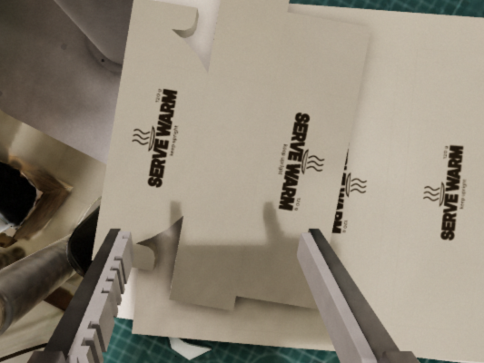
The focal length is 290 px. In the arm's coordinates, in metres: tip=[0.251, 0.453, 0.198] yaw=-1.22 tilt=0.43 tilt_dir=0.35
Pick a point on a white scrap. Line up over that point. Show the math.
White scrap: at (176, 344)
Spot straight below the gripper: (208, 200)
Offset right in the image ≈ -0.026 m
Offset up in the image ≈ -0.128 m
Image right, in the arm's axes = (cos(yaw), sin(yaw)) = (cos(-1.22), sin(-1.22)) = (0.344, -0.939)
Image up, in the arm's axes = (-sin(yaw), cos(yaw)) = (0.939, 0.344)
Move = offset right × image right + offset up × image up = -0.026 × (0.344, -0.939) + (-0.128) × (0.939, 0.344) = (-0.129, -0.020) m
Target = tip + move = (0.251, 0.453) + (-0.129, -0.020) = (0.122, 0.433) m
Length of the move = √((-0.129)² + (-0.020)²) = 0.131 m
Lined up already (within 0.02 m)? 0.131 ≥ 0.02, so no
